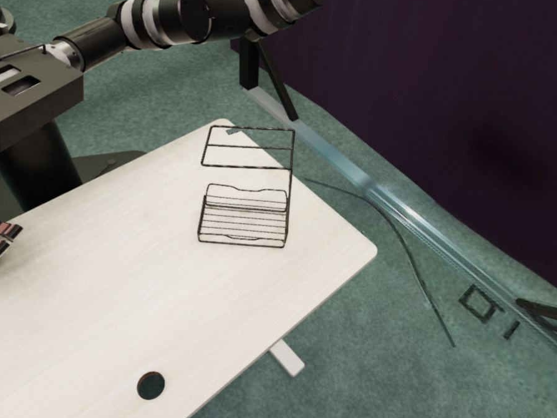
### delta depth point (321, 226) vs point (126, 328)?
~7.2 inches.

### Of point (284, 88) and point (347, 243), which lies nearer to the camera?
Point (347, 243).

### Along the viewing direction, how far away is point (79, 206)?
~40.1 inches.

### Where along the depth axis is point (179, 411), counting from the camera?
~29.9 inches.

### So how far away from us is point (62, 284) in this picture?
~35.2 inches.

